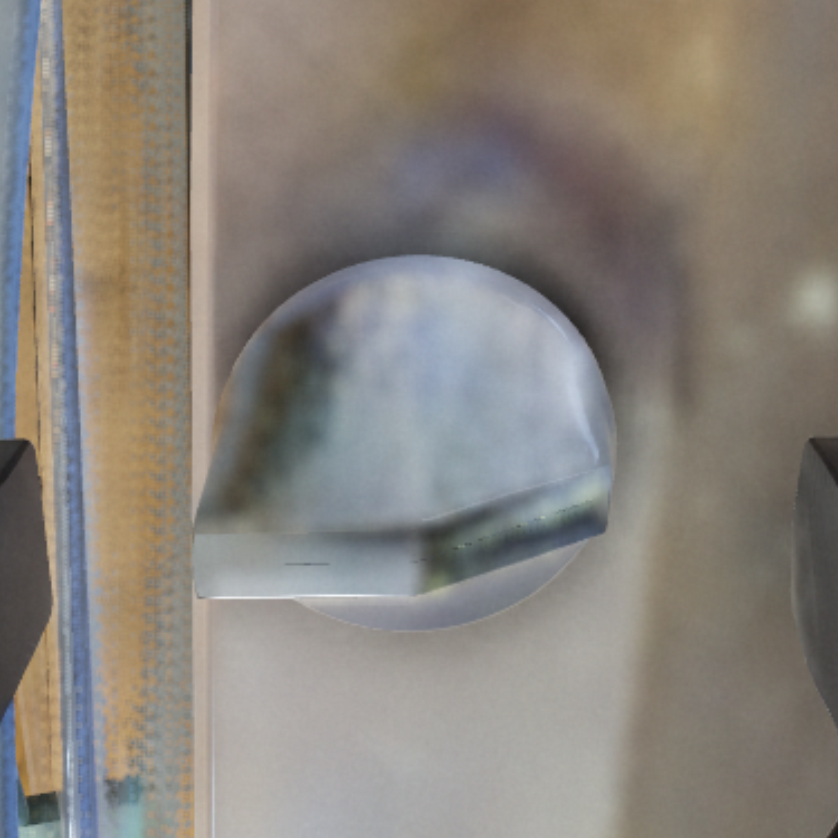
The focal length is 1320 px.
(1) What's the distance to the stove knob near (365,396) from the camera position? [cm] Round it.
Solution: 14
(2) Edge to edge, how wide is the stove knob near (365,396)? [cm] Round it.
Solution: 4
